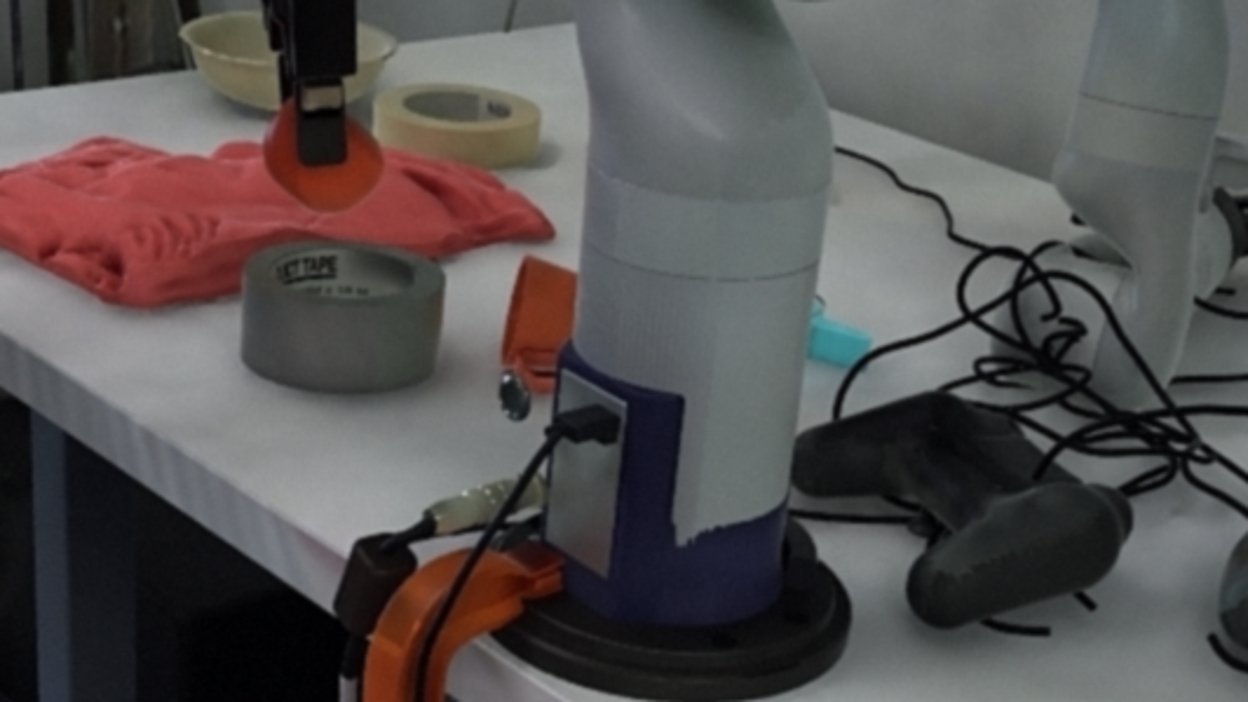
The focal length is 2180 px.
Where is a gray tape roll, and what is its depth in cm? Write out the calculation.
Location: (348, 313)
Opposite edges: (242, 313), (443, 320)
Size in pixels = √((443 − 242)² + (320 − 313)²) = 201 px
Actual size ≈ 10.2 cm
Distance = focal length × actual size ÷ size in pixels = 2180 × 10.2 ÷ 201 = 110.6 cm
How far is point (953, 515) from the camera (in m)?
0.95
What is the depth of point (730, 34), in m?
0.79
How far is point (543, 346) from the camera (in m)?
1.12
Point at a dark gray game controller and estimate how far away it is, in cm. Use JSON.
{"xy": [899, 456], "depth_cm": 99.0}
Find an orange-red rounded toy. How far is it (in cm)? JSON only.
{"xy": [320, 189], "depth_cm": 98.8}
